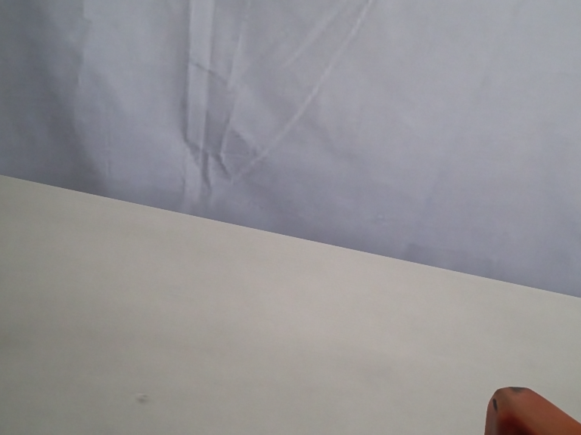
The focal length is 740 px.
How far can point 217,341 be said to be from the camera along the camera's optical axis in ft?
1.783

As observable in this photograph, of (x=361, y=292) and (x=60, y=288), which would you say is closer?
(x=60, y=288)

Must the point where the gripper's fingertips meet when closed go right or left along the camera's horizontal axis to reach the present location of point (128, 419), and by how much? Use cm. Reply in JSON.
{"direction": "left", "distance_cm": 9.1}

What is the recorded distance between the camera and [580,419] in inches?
23.88

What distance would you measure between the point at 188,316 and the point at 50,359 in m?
0.113

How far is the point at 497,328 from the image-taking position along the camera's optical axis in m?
0.683

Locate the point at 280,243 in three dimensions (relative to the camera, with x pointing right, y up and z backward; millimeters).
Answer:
(-9, -24, -686)

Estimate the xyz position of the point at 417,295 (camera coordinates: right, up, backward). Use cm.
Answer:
(11.9, -7.3, -68.7)

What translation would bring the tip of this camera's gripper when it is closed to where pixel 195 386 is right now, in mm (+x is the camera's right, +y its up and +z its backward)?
(-55, -76, -379)

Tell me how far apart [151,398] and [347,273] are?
0.839ft

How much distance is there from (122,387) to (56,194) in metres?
0.226

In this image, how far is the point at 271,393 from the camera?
20.32 inches

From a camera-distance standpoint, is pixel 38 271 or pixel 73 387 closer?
pixel 73 387

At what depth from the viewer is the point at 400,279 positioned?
2.299ft

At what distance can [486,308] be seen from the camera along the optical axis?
27.85 inches

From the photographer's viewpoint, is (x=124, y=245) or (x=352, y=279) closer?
(x=124, y=245)

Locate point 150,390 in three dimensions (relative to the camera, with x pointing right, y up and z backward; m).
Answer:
(-0.092, -0.113, -0.483)

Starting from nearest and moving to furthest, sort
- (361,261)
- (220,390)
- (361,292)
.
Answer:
(220,390), (361,292), (361,261)

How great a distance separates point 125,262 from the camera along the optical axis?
588mm

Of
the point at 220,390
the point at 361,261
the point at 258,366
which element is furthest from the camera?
the point at 361,261

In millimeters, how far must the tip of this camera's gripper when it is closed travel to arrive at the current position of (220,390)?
394

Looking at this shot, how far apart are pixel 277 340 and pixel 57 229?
0.198 m

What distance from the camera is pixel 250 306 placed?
592mm

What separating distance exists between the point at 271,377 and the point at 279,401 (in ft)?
0.073

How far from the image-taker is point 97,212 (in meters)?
0.633

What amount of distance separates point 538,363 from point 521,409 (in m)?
0.586
